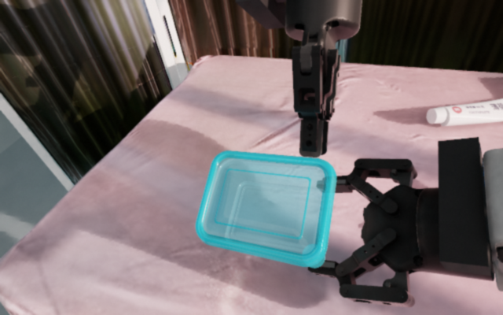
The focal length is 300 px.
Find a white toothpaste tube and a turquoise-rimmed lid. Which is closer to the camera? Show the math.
White toothpaste tube: at (465, 117), depth ≈ 51.5 cm
Turquoise-rimmed lid: at (270, 199), depth ≈ 31.5 cm
Compare the depths: 31.5 < 51.5
Closer: turquoise-rimmed lid
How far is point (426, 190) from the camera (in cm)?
27.0
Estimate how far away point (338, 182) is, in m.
0.34
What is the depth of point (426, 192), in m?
0.27
